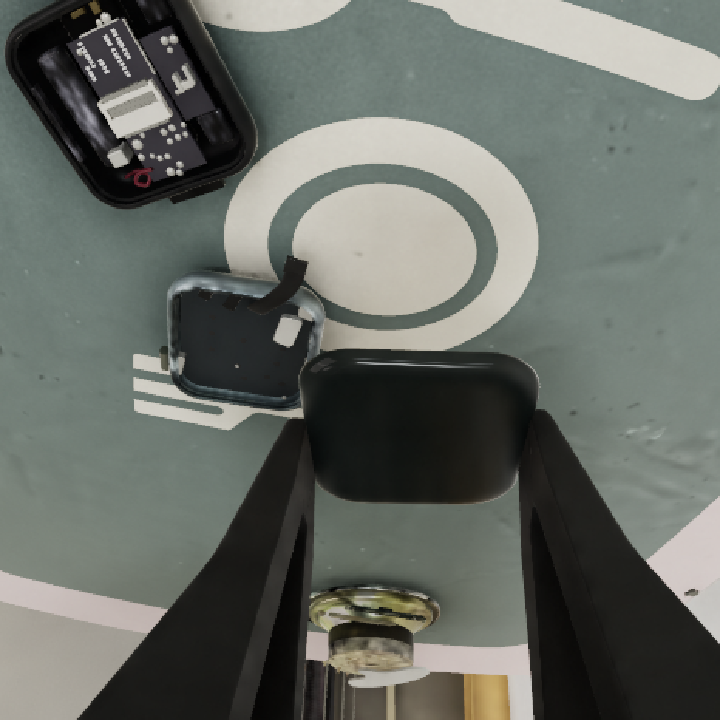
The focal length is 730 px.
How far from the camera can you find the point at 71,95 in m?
0.131

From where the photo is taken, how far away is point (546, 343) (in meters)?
0.188

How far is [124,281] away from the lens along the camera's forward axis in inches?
7.00

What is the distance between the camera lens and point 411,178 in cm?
15.1

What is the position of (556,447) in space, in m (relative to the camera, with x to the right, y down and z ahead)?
(0.028, 0.013, 0.103)

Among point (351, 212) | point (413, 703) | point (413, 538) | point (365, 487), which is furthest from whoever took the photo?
point (413, 703)

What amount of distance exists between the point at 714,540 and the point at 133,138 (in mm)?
268

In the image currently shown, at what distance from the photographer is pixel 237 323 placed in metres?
0.177

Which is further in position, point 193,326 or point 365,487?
point 193,326

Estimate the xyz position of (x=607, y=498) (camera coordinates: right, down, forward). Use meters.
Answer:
(0.088, 0.050, 0.249)

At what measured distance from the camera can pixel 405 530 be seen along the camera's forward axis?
0.270m

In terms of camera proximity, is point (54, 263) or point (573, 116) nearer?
point (573, 116)

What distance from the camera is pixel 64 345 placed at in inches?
7.80

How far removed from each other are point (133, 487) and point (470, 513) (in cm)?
12.2

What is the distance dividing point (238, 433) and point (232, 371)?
40mm

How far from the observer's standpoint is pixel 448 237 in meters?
0.162

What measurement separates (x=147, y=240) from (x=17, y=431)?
11.0 centimetres

